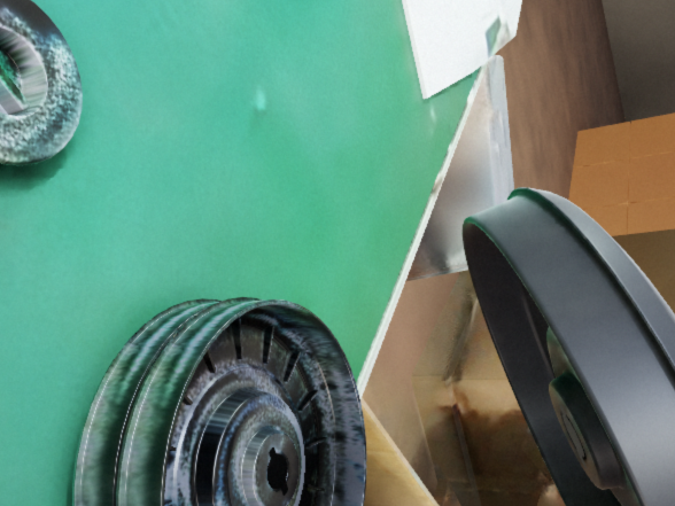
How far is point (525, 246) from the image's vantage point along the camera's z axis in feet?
0.50

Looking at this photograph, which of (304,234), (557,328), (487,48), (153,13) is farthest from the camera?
(487,48)

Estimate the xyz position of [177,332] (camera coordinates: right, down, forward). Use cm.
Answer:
(-6.0, 3.0, 25.4)

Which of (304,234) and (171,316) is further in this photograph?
(304,234)

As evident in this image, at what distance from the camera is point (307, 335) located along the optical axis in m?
0.31

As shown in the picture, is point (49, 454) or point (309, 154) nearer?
point (49, 454)

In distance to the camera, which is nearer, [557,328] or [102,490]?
[557,328]

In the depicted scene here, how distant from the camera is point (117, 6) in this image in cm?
28.0

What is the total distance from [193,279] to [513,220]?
17.5 cm

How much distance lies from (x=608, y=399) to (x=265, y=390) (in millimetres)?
186

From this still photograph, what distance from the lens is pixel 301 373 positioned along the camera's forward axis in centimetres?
32.1

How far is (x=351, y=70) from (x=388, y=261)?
13.4 cm

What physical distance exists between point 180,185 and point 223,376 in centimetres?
8.9

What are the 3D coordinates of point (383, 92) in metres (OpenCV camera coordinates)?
(0.035, -0.120, 0.504)

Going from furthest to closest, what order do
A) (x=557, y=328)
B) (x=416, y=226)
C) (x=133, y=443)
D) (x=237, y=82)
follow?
(x=416, y=226) → (x=237, y=82) → (x=133, y=443) → (x=557, y=328)

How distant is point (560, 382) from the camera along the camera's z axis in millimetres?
187

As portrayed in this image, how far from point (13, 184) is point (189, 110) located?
0.10 meters

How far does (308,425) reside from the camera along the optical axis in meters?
0.32

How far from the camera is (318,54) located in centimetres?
42.3

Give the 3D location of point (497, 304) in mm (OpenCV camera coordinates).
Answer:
(58, 19, 247)

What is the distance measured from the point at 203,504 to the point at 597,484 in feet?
0.45

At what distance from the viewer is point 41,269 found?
0.23 m

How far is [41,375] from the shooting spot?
23.1 centimetres
